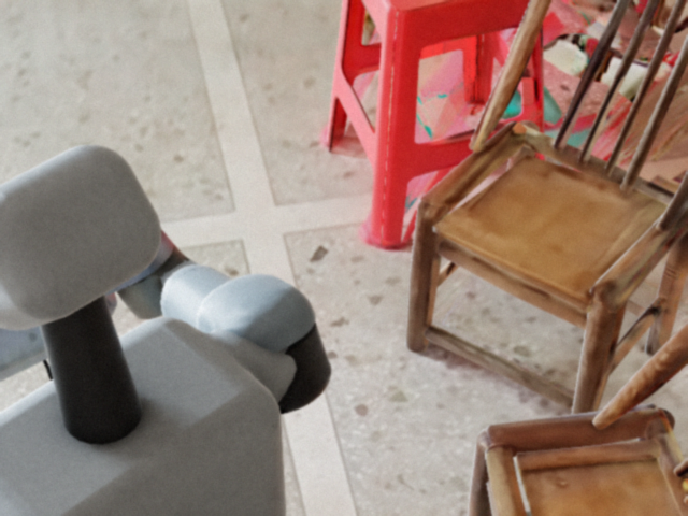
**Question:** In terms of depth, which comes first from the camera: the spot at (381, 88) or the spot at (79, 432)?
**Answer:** The spot at (79, 432).

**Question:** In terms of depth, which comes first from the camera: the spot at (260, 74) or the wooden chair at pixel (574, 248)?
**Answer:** The wooden chair at pixel (574, 248).

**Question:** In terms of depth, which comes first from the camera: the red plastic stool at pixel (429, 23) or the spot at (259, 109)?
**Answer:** The red plastic stool at pixel (429, 23).

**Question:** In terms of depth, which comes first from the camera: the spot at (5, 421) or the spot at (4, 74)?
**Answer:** The spot at (5, 421).

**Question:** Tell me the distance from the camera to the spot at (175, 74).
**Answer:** Approximately 10.1 feet.

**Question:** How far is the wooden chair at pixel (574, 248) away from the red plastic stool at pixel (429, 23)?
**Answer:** Approximately 1.5 feet.

